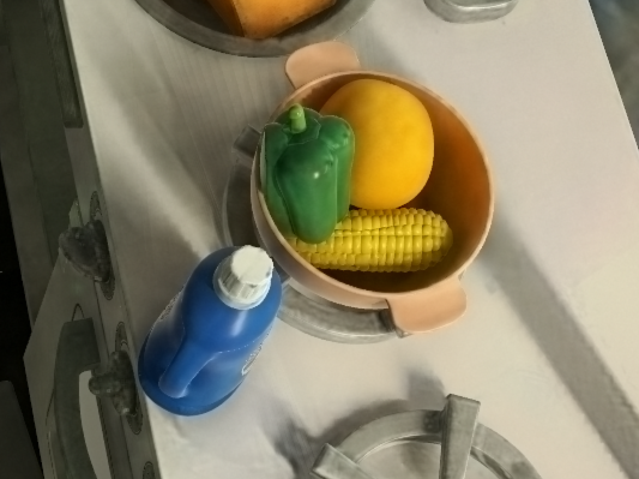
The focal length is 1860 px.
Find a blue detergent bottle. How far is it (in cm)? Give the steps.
Location: (179, 353)
Opposite edges: (168, 304), (255, 362)
Apparent size = sqrt((255 - 168)^2 + (362 - 304)^2) = 105 px
Physical size ≈ 5.0 cm
Depth = focal length * physical size / apparent size = 1860 * 5.0 / 105 = 88.6 cm
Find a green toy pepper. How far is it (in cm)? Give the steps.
Location: (313, 192)
Opposite edges: (299, 238), (311, 109)
Apparent size = sqrt((311 - 299)^2 + (238 - 109)^2) = 130 px
Physical size ≈ 6.2 cm
Depth = focal length * physical size / apparent size = 1860 * 6.2 / 130 = 88.7 cm
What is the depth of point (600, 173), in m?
1.018
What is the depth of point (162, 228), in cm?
96.1
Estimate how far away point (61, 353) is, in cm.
104.3
